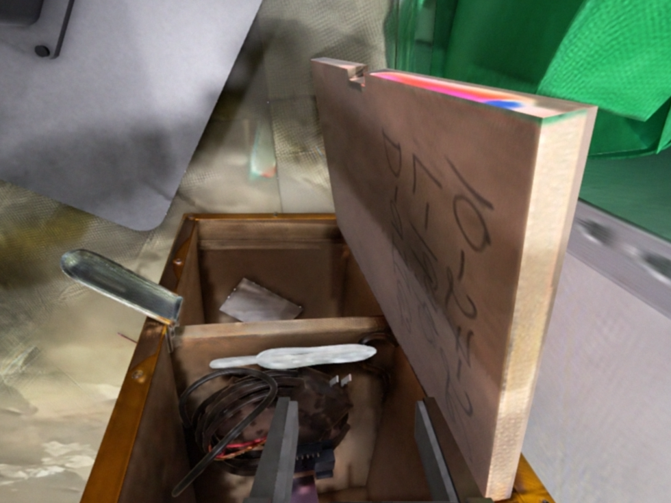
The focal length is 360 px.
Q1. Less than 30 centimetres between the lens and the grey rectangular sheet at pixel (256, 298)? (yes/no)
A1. No

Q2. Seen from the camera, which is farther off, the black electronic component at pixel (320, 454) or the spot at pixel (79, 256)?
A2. The black electronic component at pixel (320, 454)

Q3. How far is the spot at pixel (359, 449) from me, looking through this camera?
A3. 43.5 centimetres

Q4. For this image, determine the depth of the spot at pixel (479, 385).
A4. 16.5 centimetres

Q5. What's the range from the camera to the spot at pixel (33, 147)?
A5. 38.4 centimetres

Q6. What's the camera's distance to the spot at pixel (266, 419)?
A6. 32.9 centimetres

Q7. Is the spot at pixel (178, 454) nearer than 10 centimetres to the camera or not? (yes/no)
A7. No

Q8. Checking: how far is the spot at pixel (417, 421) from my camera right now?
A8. 13.2 centimetres

